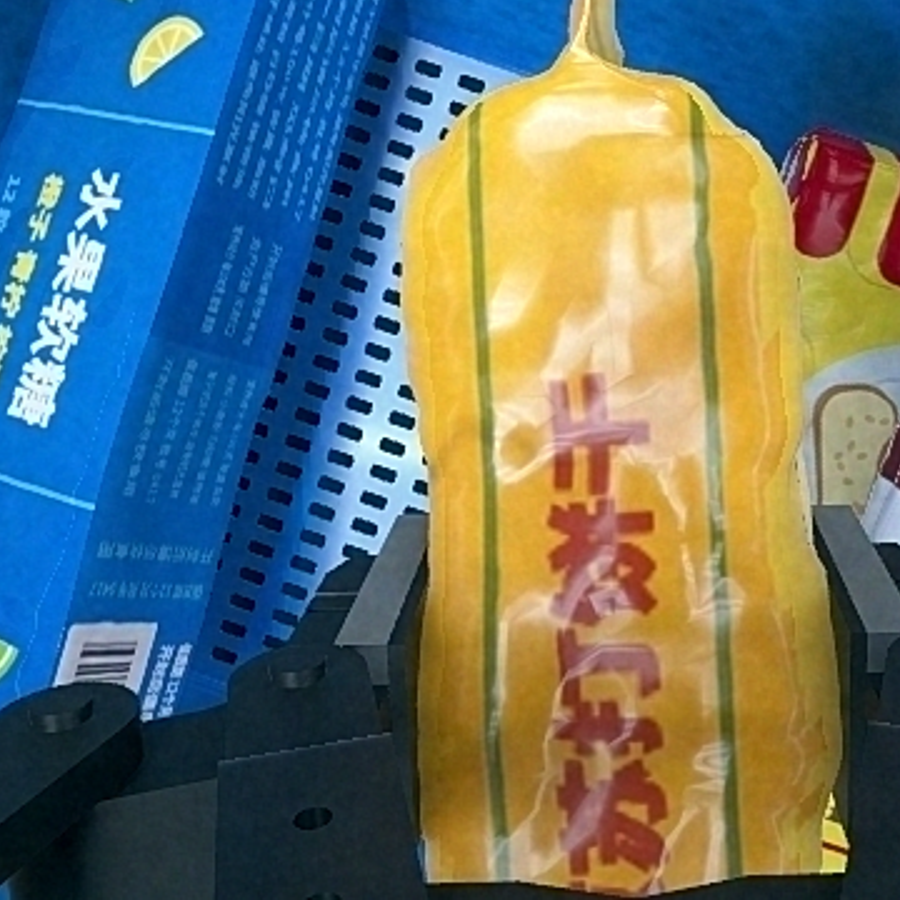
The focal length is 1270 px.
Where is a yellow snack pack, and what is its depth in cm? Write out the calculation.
Location: (691, 708)
Endpoints: (417, 409), (804, 394)
Size in pixels = √((804 - 417)² + (409 - 394)²) = 387 px
Actual size ≈ 3.9 cm
Depth = focal length × actual size / size in pixels = 1270 × 3.9 / 387 = 12.8 cm
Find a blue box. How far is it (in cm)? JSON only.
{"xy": [126, 196], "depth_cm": 27.0}
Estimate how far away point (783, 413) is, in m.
0.124
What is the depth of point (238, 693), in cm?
10.8
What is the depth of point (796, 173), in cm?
29.2
